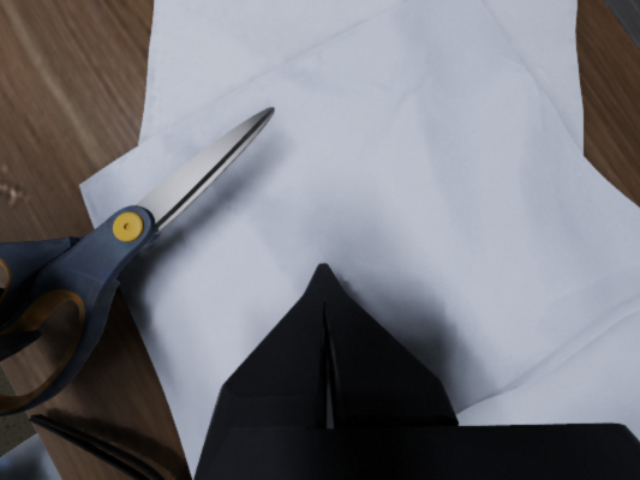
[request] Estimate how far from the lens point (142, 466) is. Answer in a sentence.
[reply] The depth is 12.3 cm.
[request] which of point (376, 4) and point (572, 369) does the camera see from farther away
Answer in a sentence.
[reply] My answer is point (376, 4).
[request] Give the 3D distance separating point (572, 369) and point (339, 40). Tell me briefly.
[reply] Just about 23.5 cm.
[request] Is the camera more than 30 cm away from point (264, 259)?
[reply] No.
